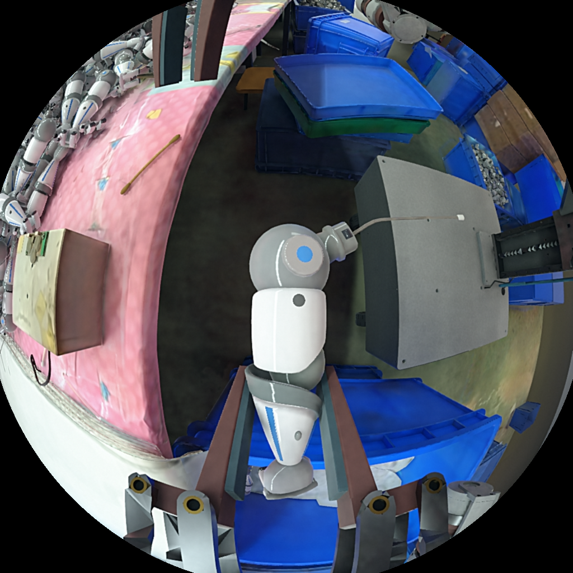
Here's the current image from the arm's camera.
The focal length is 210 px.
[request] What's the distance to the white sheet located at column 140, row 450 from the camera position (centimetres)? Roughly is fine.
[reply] around 11 cm
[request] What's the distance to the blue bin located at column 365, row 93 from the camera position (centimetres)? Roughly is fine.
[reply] around 45 cm
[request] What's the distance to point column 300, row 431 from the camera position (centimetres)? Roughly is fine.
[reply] around 7 cm
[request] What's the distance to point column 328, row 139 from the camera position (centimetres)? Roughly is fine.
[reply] around 62 cm
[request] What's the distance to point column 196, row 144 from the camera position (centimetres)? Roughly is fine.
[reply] around 17 cm
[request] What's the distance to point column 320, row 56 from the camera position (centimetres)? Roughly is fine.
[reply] around 42 cm
